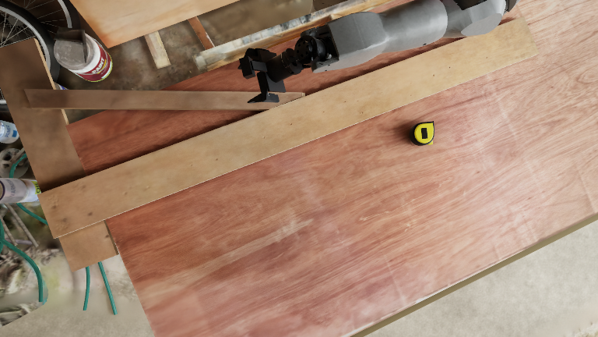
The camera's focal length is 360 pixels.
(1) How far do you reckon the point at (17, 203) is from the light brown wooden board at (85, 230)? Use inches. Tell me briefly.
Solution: Estimated: 36.3 in.
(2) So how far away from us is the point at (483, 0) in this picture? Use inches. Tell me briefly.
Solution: About 32.9 in from the camera.
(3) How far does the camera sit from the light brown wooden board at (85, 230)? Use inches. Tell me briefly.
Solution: It's roughly 38.5 in from the lens.
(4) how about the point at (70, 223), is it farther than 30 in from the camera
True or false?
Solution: True.
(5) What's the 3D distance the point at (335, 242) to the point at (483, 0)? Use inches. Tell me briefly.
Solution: ~28.1 in
